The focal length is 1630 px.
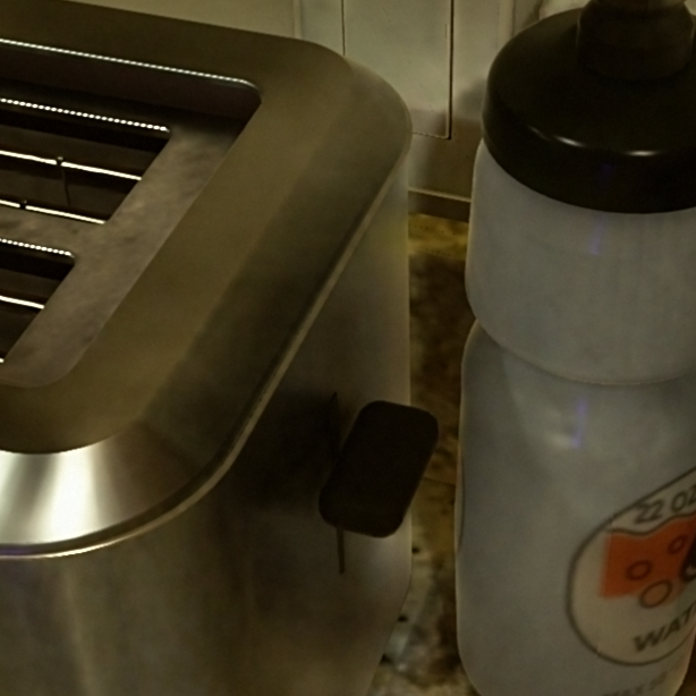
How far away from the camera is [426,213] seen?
528mm

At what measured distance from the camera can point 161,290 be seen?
0.348 metres

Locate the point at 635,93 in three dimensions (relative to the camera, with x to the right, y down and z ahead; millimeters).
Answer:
(63, -56, 357)

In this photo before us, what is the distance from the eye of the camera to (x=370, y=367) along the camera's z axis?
41.6 centimetres

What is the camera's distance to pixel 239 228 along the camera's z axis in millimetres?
362

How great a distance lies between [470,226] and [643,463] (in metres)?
0.073

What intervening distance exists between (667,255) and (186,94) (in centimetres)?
13.4

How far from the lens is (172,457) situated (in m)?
0.317

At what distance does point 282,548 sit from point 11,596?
0.076m

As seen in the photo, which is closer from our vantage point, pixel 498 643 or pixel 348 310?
pixel 348 310

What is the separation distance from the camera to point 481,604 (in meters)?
0.465

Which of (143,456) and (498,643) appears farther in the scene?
(498,643)

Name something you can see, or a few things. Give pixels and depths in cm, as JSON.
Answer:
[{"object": "bottle", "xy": [560, 585], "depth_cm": 43.7}]

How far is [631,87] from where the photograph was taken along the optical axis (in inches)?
14.10

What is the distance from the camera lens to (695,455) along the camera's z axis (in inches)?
16.22

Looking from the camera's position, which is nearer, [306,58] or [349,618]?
[306,58]

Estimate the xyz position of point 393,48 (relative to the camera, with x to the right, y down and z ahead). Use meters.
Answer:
(0.014, -0.088, 0.482)

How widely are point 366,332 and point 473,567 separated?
91 millimetres
